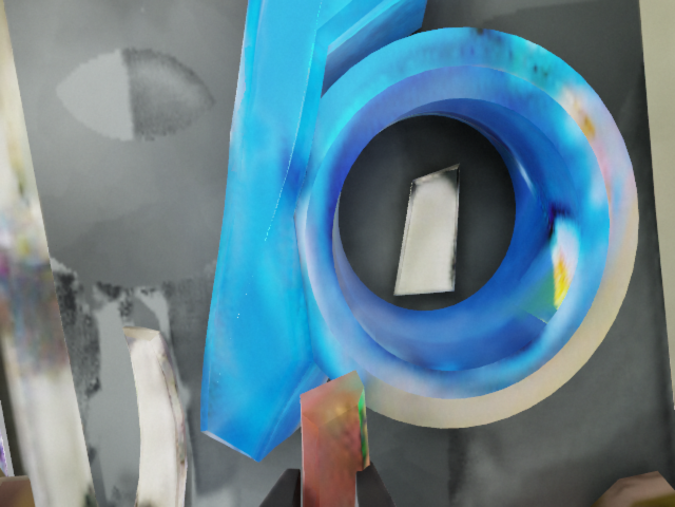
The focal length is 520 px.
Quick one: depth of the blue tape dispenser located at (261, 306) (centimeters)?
14.0 centimeters
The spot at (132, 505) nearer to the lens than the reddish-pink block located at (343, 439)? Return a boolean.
false
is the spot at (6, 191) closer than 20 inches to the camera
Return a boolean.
true
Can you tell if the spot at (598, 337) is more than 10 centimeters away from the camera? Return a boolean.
true
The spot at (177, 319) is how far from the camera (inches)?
7.8 inches
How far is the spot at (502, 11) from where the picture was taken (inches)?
7.1 inches
